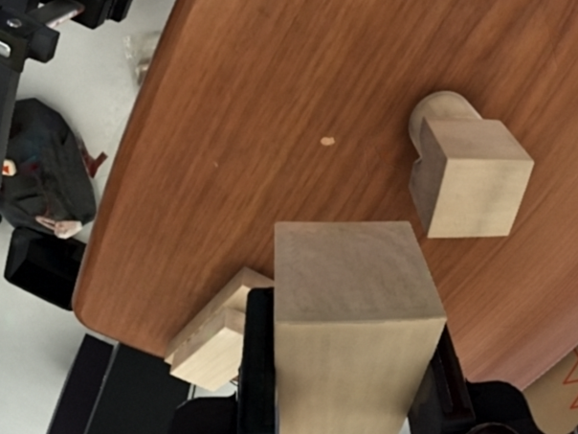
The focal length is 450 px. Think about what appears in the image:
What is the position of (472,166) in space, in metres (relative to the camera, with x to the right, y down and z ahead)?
(0.053, -0.013, 0.122)

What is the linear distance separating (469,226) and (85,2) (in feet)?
0.768

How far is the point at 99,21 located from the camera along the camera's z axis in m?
0.234

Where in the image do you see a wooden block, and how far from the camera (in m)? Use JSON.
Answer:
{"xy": [455, 169], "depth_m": 0.123}

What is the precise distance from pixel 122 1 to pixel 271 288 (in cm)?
24.0

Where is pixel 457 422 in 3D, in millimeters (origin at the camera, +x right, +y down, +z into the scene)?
(29, 37, 70)

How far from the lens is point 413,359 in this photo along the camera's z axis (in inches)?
3.16

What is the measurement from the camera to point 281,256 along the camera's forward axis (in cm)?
8.7

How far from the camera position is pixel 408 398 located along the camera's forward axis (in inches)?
3.50

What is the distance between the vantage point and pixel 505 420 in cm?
7.2

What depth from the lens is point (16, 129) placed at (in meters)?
0.897

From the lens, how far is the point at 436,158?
12.9 cm

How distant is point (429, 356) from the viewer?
80 millimetres

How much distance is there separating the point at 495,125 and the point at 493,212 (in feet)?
0.100
